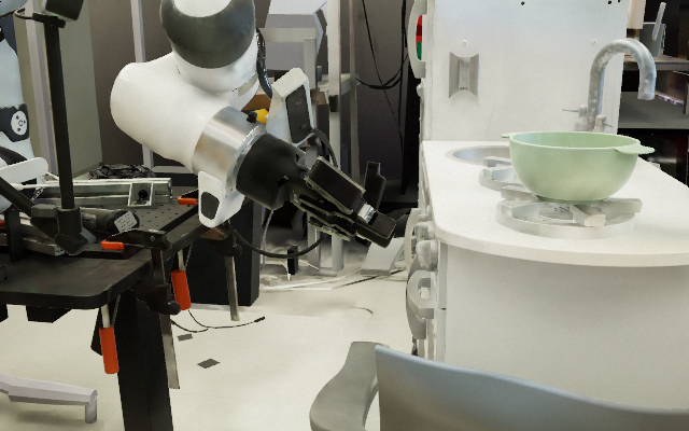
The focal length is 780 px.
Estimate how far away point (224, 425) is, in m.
2.12
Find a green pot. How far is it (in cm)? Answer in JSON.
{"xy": [547, 157], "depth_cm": 69.5}
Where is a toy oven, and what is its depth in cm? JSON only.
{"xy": [420, 280], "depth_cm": 93.7}
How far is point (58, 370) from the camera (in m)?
2.45
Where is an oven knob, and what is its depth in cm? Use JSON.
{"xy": [430, 264], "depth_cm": 80.8}
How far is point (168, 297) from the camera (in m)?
1.12
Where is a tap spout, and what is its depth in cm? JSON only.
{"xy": [592, 108], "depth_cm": 107.1}
